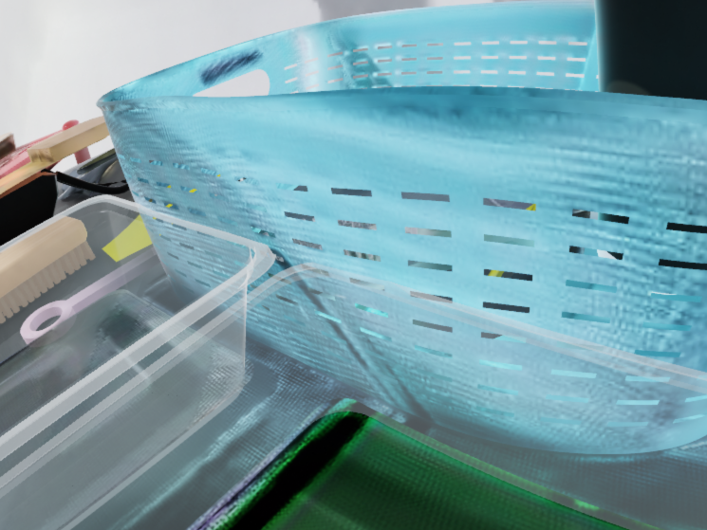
In this image, the depth of the spot at 555,304 is roughly 9 centimeters.
In this image, the depth of the spot at 698,227 is roughly 12 centimeters.
In this image, the depth of the spot at 702,235 is roughly 7 centimeters.
In this image, the depth of the spot at 237,228 is roughly 14 centimeters.
In this image, the depth of the spot at 398,237 is roughly 10 centimeters.
In this image, the depth of the spot at 521,248 is roughly 9 centimeters.
The spot at 126,116 is at a depth of 15 centimeters.
